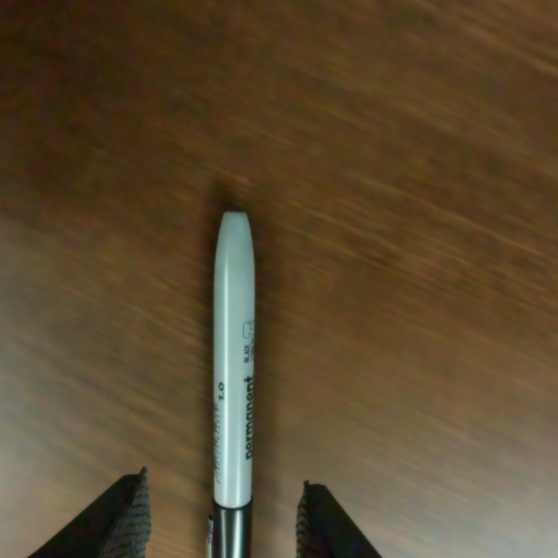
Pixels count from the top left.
i need the depth for pixel column 495, row 419
(A) 3.2 cm (B) 7.0 cm (C) 15.3 cm (D) 33.7 cm
Answer: C
Of pixel column 307, row 486 and pixel column 19, row 422, which has the smaller depth?
(A) pixel column 19, row 422 (B) pixel column 307, row 486
Answer: B
Report the depth value at pixel column 294, row 10.
(A) 13.4 cm (B) 18.9 cm
Answer: A
How far into the scene is pixel column 180, row 156, counting from the camera?
(A) 36.4 cm (B) 59.1 cm (C) 13.8 cm (D) 22.4 cm
Answer: C
In this image, is pixel column 388, row 319 over 36 cm away from the camera?
(A) Yes (B) No
Answer: B
Could you estimate how far pixel column 227, row 452 is from the camera?
(A) 26.3 cm (B) 7.2 cm (C) 3.8 cm (D) 13.8 cm
Answer: D
